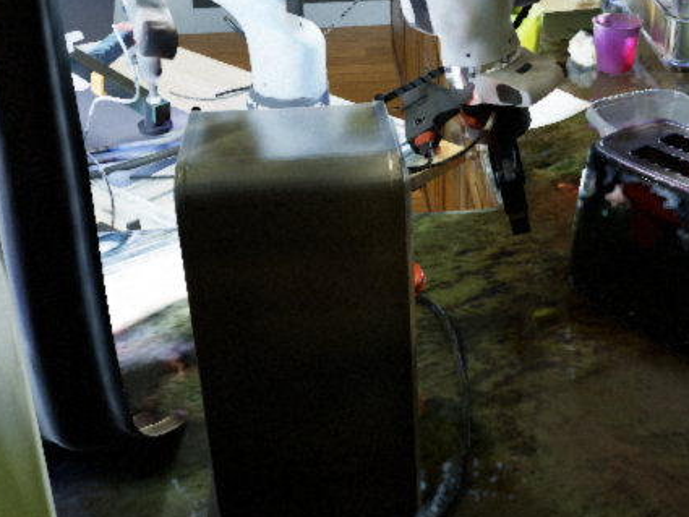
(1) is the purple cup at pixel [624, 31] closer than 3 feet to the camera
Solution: no
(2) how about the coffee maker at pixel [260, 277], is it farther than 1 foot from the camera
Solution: yes
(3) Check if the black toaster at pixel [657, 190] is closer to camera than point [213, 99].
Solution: yes
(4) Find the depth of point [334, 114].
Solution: roughly 3.6 feet
